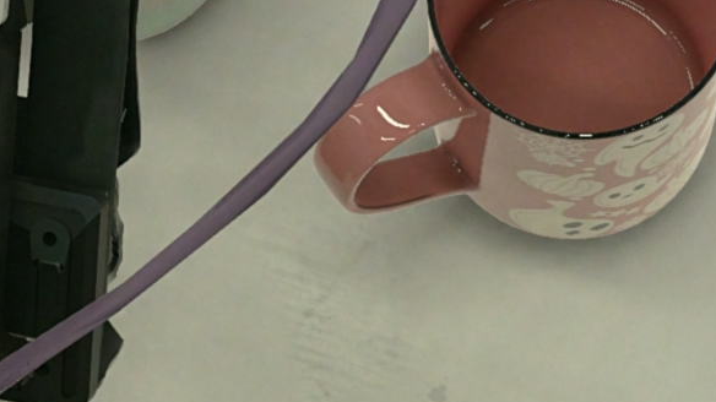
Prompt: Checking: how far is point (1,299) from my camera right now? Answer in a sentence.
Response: It's about 68.0cm away.

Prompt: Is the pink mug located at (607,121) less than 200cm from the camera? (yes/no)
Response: Yes

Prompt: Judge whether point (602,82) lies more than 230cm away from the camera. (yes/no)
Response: No

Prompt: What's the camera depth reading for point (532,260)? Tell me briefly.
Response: Maybe 99.1cm.

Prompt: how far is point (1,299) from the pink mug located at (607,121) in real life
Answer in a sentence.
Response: My estimate is 35.1cm.

